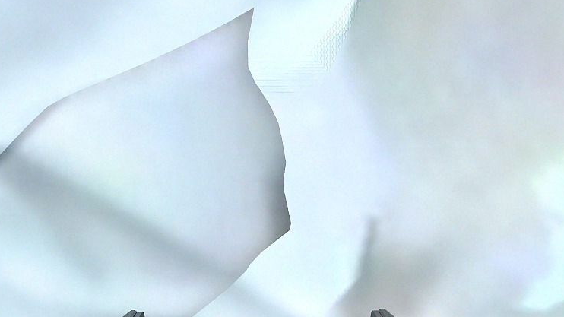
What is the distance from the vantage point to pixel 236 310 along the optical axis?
225 millimetres

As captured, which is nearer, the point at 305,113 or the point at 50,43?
the point at 50,43

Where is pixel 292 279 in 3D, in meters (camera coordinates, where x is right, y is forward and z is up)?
(0.003, 0.216, -0.037)

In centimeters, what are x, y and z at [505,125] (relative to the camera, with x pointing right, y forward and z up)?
(6.0, 19.0, 0.9)

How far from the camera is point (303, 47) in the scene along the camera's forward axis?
0.16 m

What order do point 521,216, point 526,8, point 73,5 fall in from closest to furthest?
point 73,5
point 526,8
point 521,216

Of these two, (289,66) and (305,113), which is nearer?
(289,66)

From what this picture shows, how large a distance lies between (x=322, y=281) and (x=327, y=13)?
0.09 meters

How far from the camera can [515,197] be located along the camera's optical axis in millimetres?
199

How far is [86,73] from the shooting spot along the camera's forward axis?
0.17 metres

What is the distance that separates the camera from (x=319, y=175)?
198 millimetres

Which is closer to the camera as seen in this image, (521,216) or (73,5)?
(73,5)

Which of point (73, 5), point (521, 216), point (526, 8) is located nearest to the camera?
point (73, 5)

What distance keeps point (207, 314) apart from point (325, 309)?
0.04 meters

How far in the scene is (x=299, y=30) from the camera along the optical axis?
157 millimetres

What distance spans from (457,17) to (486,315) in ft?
0.32

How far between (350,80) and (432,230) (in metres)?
0.05

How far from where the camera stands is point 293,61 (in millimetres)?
164

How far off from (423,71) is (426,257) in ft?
0.20

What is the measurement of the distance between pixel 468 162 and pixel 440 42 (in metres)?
0.04

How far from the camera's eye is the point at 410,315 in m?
0.22

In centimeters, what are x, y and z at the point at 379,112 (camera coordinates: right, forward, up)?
(2.6, 18.9, 1.3)

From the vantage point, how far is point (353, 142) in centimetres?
19.2
